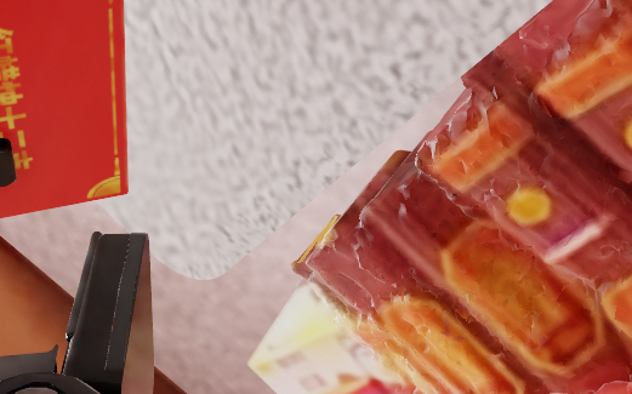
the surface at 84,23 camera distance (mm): 319
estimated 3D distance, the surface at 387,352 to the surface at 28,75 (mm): 1222
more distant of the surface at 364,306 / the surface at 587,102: surface at 364,306
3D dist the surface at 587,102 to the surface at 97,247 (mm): 941
